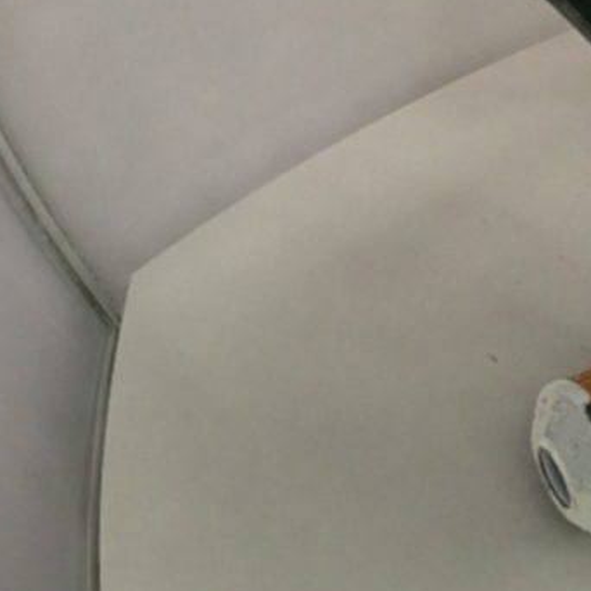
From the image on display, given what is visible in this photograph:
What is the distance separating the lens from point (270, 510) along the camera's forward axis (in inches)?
5.98

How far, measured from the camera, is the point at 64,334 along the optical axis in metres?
0.418

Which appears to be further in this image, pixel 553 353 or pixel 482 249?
pixel 482 249

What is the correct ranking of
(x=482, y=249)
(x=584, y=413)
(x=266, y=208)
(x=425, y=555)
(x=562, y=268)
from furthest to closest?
(x=266, y=208)
(x=482, y=249)
(x=562, y=268)
(x=425, y=555)
(x=584, y=413)

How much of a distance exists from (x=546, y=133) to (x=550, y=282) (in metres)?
0.163

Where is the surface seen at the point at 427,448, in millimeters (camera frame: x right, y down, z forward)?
(39, 48, 137)

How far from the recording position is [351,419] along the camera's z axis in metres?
0.166

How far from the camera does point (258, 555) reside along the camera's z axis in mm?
139

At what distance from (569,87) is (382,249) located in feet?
0.798

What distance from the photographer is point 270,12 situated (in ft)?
1.500

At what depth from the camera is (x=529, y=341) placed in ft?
0.480

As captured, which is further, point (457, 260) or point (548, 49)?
point (548, 49)

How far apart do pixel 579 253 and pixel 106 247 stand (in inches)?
18.73

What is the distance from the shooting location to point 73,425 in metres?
0.339

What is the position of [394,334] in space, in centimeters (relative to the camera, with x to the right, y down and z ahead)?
(4.0, 1.6, 19.0)

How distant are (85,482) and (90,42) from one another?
40.8 cm

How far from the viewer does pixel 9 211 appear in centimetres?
43.0

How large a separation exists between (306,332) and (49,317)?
29.7 centimetres

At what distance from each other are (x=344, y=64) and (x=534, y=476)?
1.642 ft

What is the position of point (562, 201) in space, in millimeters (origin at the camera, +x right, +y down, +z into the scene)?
(127, -47, 200)

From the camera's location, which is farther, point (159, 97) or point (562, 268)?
point (159, 97)

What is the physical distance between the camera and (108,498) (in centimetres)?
20.9

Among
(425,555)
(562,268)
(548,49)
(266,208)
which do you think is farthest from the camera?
(548,49)
